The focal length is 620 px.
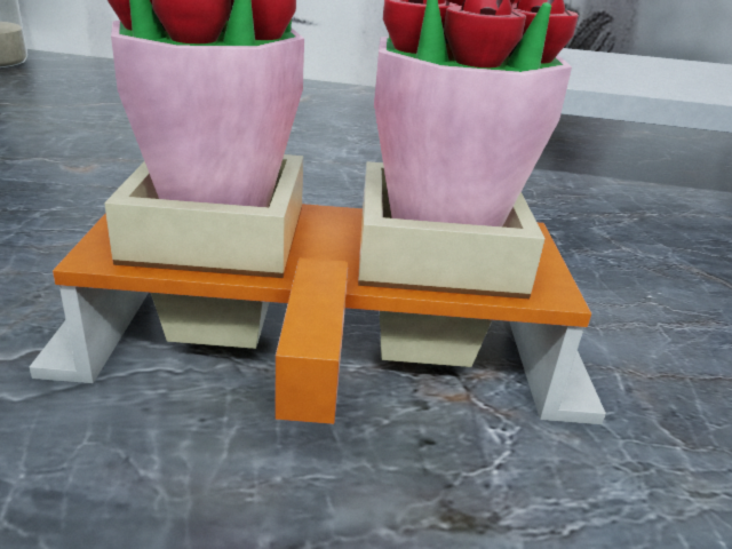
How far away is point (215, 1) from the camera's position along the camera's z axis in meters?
0.15

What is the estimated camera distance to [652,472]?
18.6 centimetres

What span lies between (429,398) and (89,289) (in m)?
0.11

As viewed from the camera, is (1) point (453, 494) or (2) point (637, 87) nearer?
(1) point (453, 494)

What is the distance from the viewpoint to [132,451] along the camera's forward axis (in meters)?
0.18

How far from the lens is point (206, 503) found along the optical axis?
163 millimetres

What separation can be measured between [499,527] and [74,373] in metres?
0.14

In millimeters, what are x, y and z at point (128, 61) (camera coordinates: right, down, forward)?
(-60, -54, 156)

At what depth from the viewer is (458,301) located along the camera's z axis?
0.584ft

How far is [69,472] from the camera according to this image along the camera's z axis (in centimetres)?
16.7

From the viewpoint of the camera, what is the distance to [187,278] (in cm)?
17.7

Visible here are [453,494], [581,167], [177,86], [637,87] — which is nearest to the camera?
[177,86]

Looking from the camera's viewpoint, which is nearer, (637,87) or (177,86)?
(177,86)

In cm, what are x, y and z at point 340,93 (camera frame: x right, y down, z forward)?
(-2.2, -15.7, 54.1)

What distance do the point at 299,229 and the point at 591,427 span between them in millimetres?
114

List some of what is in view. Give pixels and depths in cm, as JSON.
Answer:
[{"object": "beige square container", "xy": [261, 238], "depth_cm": 17.5}]

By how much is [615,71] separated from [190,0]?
12.61 inches

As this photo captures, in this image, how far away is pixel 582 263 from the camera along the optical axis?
29.8cm
